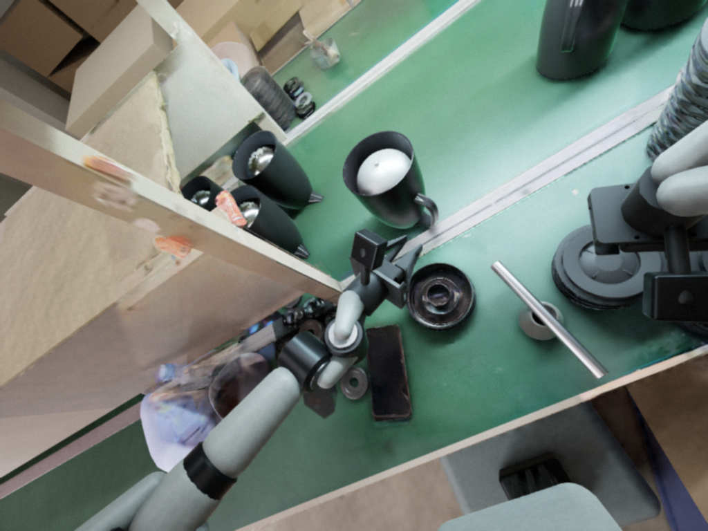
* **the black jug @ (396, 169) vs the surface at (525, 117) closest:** The black jug @ (396, 169).
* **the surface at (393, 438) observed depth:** 527 mm.
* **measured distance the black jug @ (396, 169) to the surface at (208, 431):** 715 mm.
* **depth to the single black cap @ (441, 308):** 554 mm.
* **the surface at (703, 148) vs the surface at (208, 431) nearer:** The surface at (703, 148).
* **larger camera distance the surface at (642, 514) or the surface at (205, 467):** The surface at (642, 514).
